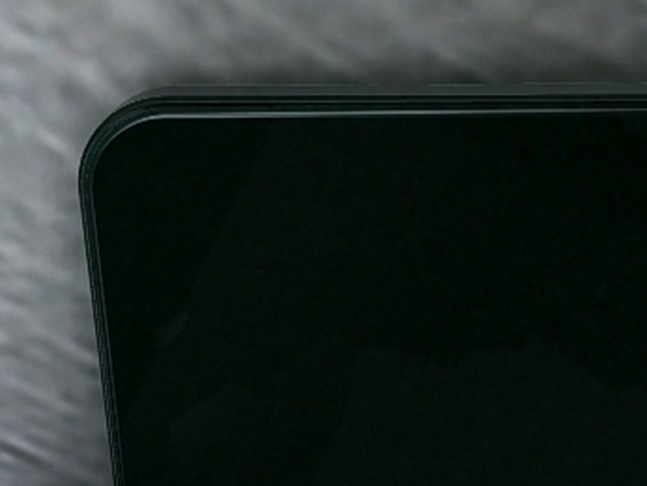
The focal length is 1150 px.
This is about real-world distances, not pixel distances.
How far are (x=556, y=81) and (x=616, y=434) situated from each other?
0.138 feet

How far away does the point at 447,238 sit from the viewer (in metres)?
0.126

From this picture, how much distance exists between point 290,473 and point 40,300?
0.124 feet

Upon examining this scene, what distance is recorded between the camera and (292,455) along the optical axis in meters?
0.138

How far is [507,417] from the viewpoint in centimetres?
13.4

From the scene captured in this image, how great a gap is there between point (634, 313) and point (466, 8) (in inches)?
1.54

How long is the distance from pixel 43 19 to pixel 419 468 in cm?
6.8

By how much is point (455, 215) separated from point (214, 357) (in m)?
0.033

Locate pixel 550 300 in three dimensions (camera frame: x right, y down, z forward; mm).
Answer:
(26, 6, 128)

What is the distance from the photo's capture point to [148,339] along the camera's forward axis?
134 millimetres

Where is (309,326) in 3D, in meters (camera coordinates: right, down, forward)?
(-0.002, 0.009, 0.132)

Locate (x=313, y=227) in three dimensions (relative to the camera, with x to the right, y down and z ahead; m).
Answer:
(-0.001, -0.002, 0.127)

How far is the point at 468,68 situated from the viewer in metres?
0.131

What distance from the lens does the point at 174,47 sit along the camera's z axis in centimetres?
13.2

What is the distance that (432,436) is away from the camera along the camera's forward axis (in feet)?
0.445

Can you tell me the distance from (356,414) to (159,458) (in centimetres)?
2.4

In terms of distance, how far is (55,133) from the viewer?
0.137 m

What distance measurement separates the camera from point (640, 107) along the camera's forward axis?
0.119 metres
